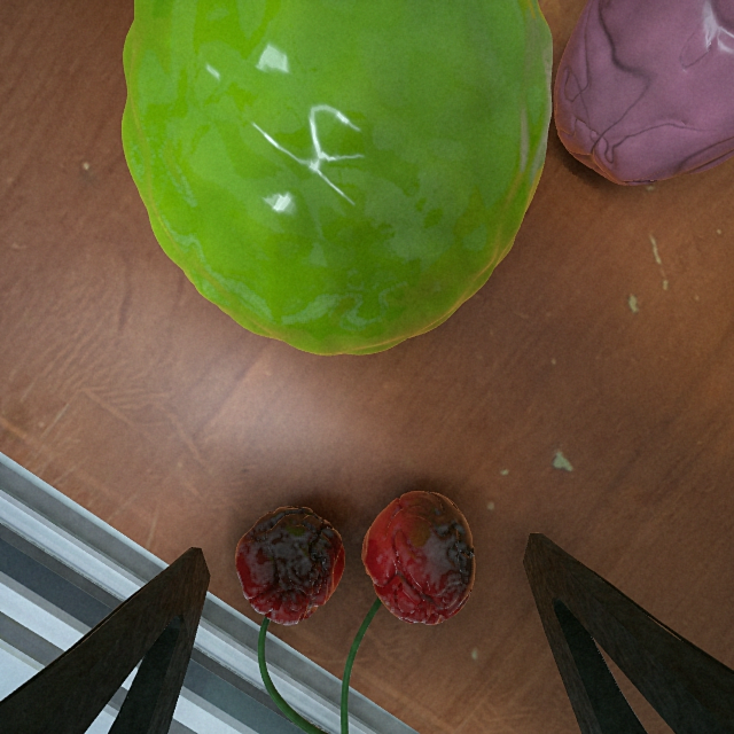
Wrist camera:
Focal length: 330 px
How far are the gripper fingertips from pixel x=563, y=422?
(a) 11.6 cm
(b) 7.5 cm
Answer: (b)
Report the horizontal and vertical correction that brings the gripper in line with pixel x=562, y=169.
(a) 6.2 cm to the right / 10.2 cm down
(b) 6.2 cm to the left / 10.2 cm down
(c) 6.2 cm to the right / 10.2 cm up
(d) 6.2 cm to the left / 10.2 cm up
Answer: (c)
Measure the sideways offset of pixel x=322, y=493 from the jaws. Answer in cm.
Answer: 1.4 cm to the left
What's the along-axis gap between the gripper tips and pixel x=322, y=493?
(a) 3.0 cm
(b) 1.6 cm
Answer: (b)
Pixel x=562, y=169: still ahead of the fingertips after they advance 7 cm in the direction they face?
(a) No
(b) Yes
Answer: (a)
